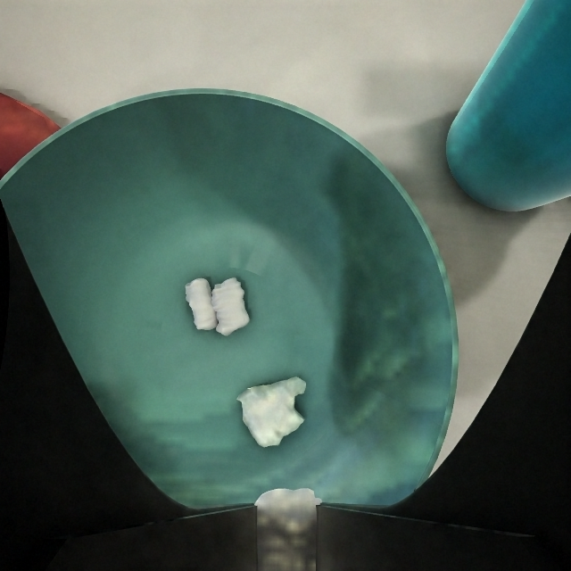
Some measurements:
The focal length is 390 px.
- Taking the white foam scrap at pixel (282, 418) as the reference, how far behind it is the spot at pixel (353, 14) in depth, in inches?
- Roughly 1.4 inches farther from the camera.
- Pick the nearer of the spot at pixel (425, 128) and the spot at pixel (21, 179).
- the spot at pixel (21, 179)
- Tell me whether the spot at pixel (47, 239) is closer to the camera than the spot at pixel (481, 277).
- yes
- How far apart are the spot at pixel (353, 14) and the white foam scrap at pixel (282, 418) in real space, point to point, in inches?
- I get 8.4 inches.
- How far does the spot at pixel (347, 226) lie from the point of view of this shot, in inches?
- It's 6.6 inches away.
- Guess how far the spot at pixel (127, 288) is from the lens. In inches, please.
- About 7.3 inches from the camera.
